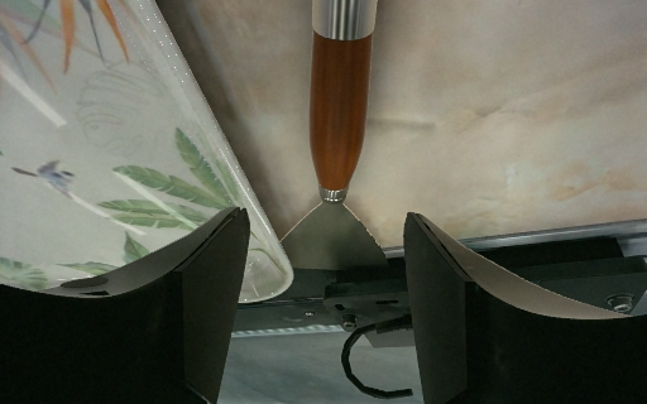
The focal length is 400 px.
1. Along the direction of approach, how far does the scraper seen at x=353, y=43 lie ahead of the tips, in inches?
Still 1.3 inches.
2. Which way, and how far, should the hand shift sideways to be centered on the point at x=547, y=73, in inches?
Approximately 3.2 inches to the right.
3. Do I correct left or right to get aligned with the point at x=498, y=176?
That's right.
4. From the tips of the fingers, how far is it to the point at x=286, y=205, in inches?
Something like 3.6 inches.
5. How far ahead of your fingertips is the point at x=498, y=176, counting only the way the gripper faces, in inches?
Around 2.0 inches forward.
